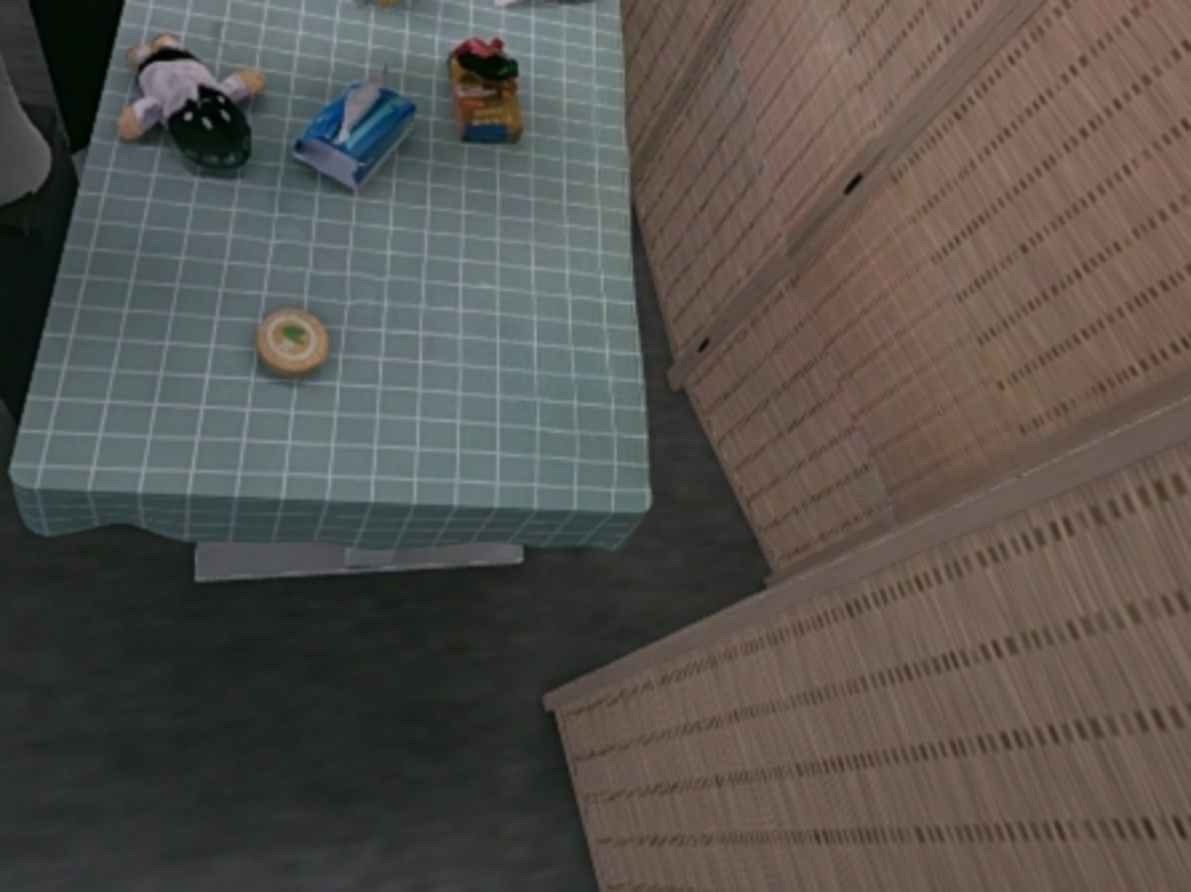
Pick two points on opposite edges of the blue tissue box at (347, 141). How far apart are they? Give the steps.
Real size ≈ 14.0 cm
Edges: (323, 171), (391, 90)
Size in the image = √((391 − 323)² + (171 − 90)²) = 106 px
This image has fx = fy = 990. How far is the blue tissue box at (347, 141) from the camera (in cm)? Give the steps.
Depth = focal length × real size / size in the image = 990 × 14.0 / 106 = 130.8 cm
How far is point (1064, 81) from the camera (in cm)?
118.1
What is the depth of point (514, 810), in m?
1.699
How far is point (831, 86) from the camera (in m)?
1.574
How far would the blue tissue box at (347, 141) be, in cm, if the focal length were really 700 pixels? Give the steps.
Depth = focal length × real size / size in the image = 700 × 14.0 / 106 = 92.5 cm
